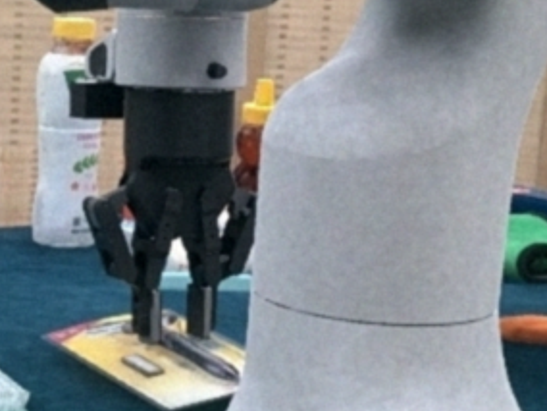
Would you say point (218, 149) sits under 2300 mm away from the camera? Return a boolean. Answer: true
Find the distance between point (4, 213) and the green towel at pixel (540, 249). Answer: 915 mm or so.
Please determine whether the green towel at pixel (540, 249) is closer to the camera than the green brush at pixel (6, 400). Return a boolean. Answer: false
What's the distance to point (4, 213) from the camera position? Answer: Somewhere near 2128 mm.
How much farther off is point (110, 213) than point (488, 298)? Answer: About 347 mm further away.
